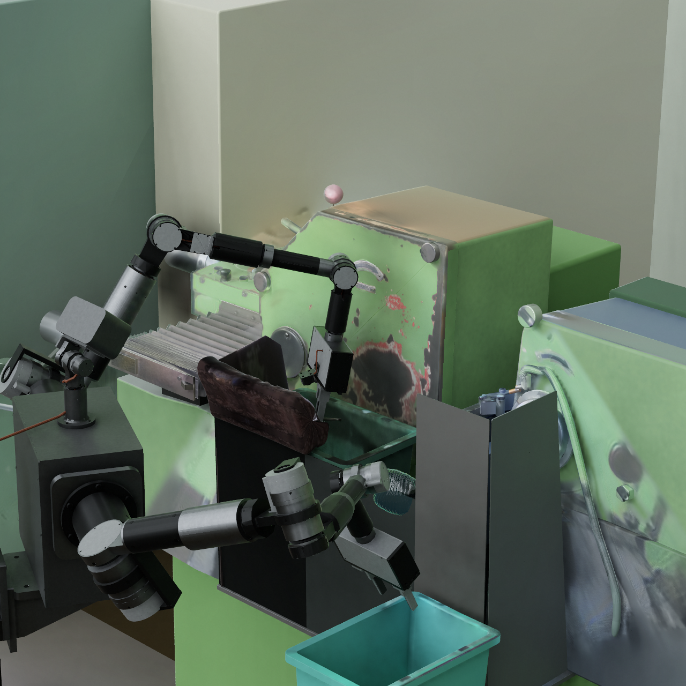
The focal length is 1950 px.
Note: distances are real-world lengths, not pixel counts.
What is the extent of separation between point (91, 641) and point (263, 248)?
1.94 metres

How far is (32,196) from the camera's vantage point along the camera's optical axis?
5330 millimetres

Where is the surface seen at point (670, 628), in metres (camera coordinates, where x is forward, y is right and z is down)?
(3.583, 0.601, 0.525)

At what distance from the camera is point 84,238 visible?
5.50 meters

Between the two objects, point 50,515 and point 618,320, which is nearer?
point 50,515

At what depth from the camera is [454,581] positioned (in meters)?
3.59

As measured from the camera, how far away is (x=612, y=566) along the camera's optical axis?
363.2 centimetres

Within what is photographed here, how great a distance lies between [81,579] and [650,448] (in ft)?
3.44

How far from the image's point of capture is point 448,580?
3601 mm

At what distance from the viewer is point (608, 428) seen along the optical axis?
3609 millimetres

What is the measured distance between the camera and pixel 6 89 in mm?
5172

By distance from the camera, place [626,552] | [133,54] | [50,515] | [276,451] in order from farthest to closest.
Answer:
1. [133,54]
2. [276,451]
3. [626,552]
4. [50,515]

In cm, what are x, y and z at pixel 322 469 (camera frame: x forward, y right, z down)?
(377.1, -4.0, 24.5)

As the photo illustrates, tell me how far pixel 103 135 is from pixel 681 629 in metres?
2.54

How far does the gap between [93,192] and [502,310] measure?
6.144ft

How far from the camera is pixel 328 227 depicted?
399.6cm

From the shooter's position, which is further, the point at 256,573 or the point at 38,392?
the point at 256,573
